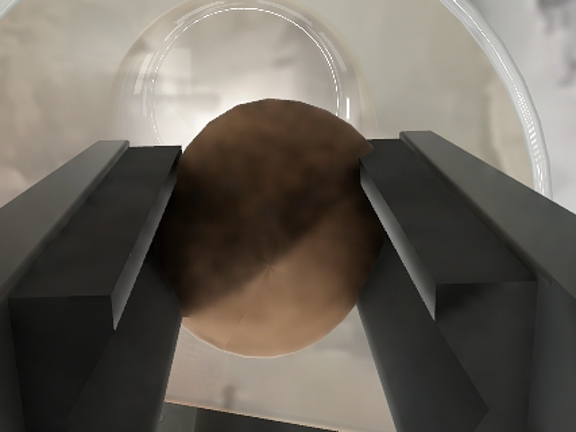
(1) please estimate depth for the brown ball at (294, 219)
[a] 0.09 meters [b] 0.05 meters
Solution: [a] 0.09 meters
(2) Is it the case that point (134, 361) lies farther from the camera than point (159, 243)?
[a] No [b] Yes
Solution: [a] No
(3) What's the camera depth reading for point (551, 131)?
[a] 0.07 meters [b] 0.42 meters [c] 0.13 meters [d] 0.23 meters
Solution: [d] 0.23 meters
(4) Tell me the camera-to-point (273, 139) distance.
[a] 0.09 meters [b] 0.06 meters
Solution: [a] 0.09 meters
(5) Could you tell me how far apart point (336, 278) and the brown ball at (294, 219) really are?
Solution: 0.01 meters
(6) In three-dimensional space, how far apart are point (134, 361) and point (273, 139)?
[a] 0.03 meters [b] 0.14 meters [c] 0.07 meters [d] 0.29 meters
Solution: [a] 0.03 meters
